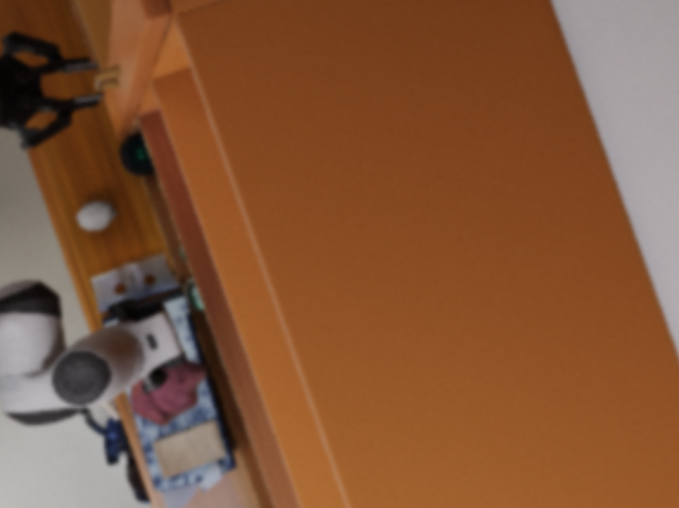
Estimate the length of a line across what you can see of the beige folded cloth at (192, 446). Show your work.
Real span ≈ 10.3 cm
Edges: (157, 460), (220, 436)
Apparent span = √((220 − 157)² + (460 − 436)²) = 67 px
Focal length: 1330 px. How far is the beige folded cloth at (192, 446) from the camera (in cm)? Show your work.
Depth = focal length × real span / apparent span = 1330 × 10.3 / 67 = 204.5 cm
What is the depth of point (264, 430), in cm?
185.4
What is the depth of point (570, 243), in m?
1.051
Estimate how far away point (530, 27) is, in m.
1.061
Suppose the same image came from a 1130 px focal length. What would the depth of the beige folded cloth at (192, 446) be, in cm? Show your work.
Depth = focal length × real span / apparent span = 1130 × 10.3 / 67 = 173.7 cm
